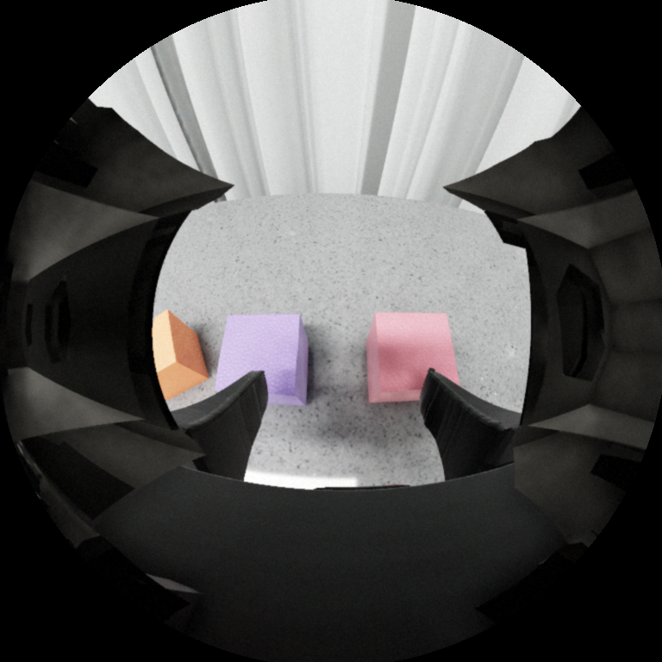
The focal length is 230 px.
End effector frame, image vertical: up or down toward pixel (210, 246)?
up

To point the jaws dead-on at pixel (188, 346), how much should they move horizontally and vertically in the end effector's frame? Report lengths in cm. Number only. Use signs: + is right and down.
[-15.1, 1.1]

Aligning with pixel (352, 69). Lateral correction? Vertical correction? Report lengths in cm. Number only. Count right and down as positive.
[1.5, -32.5]

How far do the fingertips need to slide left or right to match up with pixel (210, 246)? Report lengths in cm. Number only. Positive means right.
-19.1

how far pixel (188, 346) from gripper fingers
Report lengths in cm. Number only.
16.7

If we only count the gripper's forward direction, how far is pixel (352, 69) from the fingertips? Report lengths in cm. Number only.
15.4

